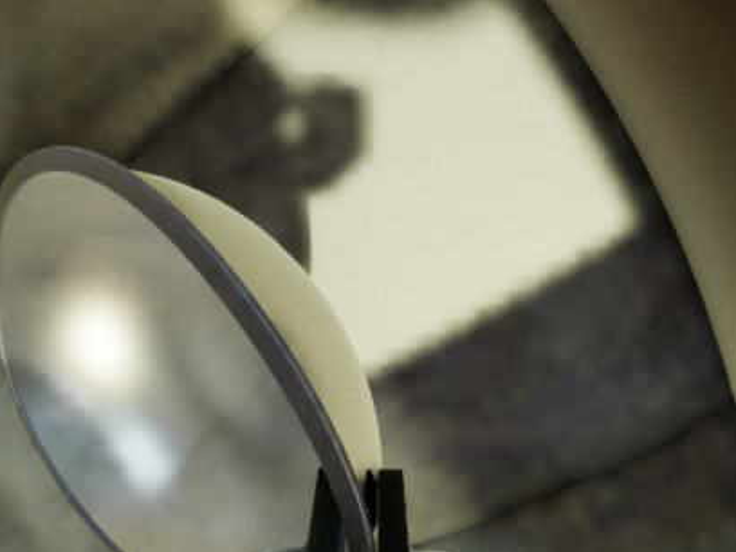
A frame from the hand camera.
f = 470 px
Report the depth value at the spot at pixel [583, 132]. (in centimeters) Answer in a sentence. Relative to the camera, the spot at pixel [583, 132] sits at a depth of 18.6 cm.
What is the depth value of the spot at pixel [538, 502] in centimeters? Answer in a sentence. From the look of it, the spot at pixel [538, 502] is 24.7 cm from the camera.
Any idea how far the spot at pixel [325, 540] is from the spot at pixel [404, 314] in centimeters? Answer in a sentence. Taking depth into account, the spot at pixel [325, 540] and the spot at pixel [404, 314] are 14.5 cm apart.
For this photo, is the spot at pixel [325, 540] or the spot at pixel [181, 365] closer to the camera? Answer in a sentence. The nearer to the camera, of the spot at pixel [325, 540] and the spot at pixel [181, 365], is the spot at pixel [325, 540].
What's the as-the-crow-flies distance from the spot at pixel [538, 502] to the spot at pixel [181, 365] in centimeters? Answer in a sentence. The Euclidean distance from the spot at pixel [538, 502] to the spot at pixel [181, 365] measures 21.6 cm.
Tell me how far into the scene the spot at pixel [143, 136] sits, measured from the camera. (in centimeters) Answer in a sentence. Relative to the camera, the spot at pixel [143, 136] sits at a depth of 21.8 cm.
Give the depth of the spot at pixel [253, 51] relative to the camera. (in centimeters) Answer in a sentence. The distance between the camera and the spot at pixel [253, 51] comes out to 20.7 cm.
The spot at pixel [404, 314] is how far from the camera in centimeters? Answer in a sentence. From the look of it, the spot at pixel [404, 314] is 23.1 cm from the camera.
